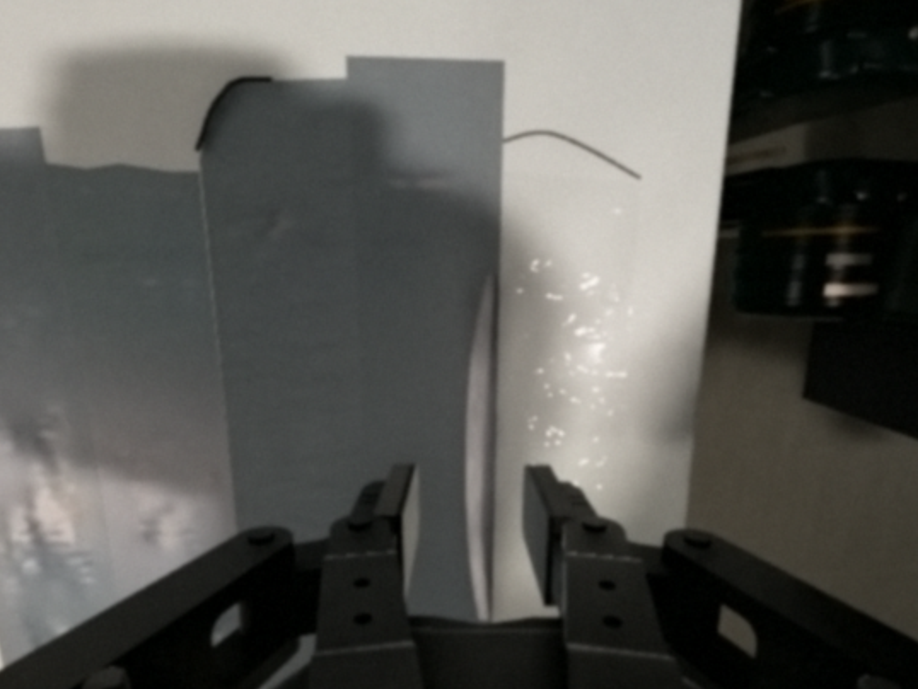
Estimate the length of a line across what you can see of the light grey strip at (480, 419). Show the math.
Real span ≈ 12.2 cm
Opposite edges: (477, 608), (483, 288)
Apparent span = √((483 − 477)² + (608 − 288)²) = 320 px
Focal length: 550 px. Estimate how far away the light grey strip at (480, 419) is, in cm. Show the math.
Depth = focal length × real span / apparent span = 550 × 12.2 / 320 = 21.0 cm
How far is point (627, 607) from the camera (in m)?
0.08
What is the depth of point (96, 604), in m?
0.22
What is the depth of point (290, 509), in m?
0.21
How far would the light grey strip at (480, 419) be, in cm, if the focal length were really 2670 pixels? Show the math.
Depth = focal length × real span / apparent span = 2670 × 12.2 / 320 = 101.8 cm
